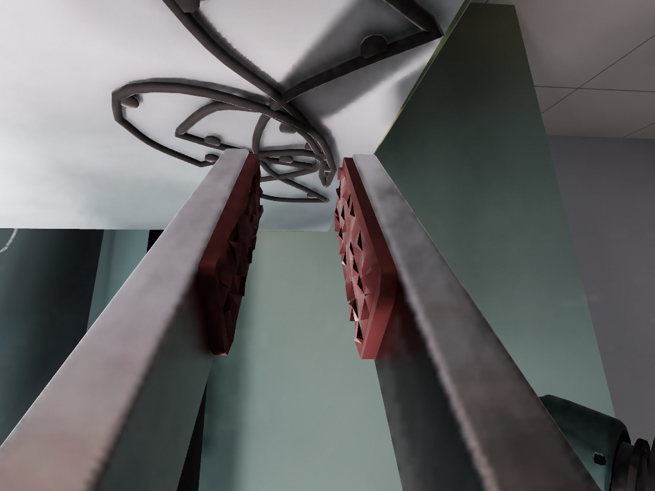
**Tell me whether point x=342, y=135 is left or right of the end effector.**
Right

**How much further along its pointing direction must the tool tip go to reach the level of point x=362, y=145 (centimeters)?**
About 4.3 centimeters

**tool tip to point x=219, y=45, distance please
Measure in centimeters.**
About 3.5 centimeters

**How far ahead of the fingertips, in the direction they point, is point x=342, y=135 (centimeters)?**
About 3.8 centimeters

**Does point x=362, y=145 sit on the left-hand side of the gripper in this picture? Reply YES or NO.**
NO

